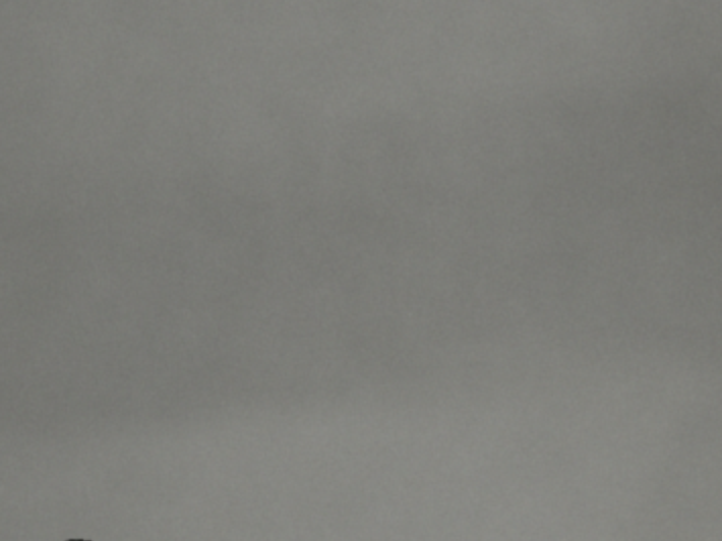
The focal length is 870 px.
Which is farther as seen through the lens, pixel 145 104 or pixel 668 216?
pixel 145 104

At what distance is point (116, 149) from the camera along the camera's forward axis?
312mm

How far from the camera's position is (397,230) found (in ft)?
0.985

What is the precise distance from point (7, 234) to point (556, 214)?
18.9 cm

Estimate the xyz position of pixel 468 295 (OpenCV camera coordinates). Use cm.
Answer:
(3.7, 0.9, 29.6)

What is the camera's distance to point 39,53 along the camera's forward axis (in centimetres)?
31.7

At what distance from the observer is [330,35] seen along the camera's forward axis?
307mm

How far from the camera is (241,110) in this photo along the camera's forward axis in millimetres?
308

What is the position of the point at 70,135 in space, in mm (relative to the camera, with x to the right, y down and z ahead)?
(-99, -46, 314)

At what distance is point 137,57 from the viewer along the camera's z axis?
313mm

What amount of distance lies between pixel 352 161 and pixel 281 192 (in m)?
0.027

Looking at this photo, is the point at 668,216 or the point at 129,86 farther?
the point at 129,86

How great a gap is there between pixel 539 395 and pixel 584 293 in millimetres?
38

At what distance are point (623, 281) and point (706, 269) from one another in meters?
0.029

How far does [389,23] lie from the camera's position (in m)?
0.305

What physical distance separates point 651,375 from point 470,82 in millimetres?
119

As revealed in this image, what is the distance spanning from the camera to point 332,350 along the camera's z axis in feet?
0.984

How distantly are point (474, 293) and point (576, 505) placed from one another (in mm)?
81

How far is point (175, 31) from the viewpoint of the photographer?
1.025 feet

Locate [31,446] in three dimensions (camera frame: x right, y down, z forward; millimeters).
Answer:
(-112, 61, 308)
